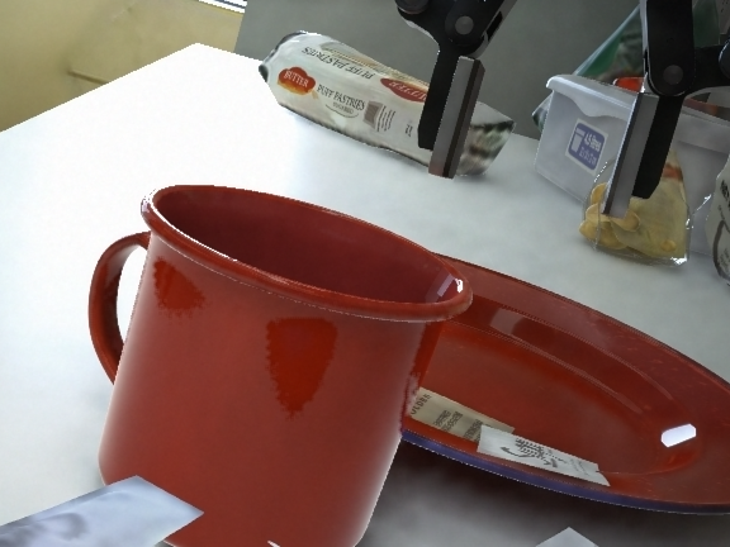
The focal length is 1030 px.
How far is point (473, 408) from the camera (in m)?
0.41
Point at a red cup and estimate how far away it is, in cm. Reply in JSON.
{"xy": [227, 407], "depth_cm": 24.9}
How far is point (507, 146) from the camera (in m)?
1.36
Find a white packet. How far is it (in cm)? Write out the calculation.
Location: (526, 450)
Opposite edges: (480, 438), (599, 470)
Size in pixels = sqrt((599 - 480)^2 + (470 - 438)^2) = 123 px
Physical size ≈ 4.4 cm
Depth = focal length * physical size / size in pixels = 1030 * 4.4 / 123 = 36.8 cm
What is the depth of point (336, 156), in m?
0.92
